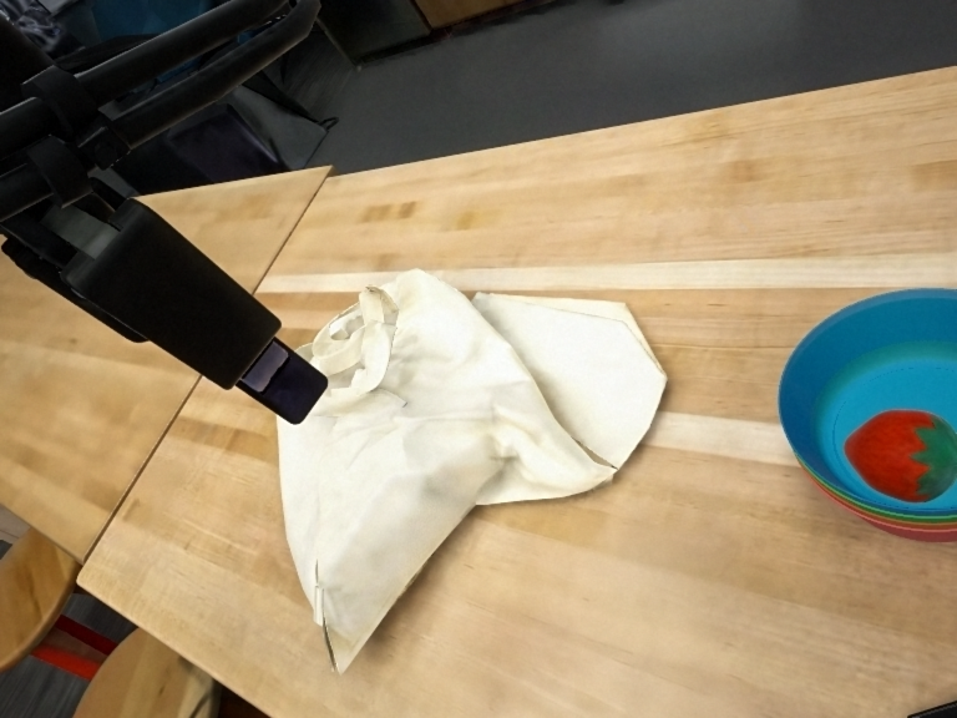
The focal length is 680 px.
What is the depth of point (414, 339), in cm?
58.5
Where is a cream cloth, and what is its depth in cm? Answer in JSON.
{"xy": [409, 438], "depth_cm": 48.3}
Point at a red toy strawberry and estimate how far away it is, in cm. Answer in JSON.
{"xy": [896, 440], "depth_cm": 31.2}
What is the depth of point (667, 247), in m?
0.551
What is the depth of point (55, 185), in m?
0.082
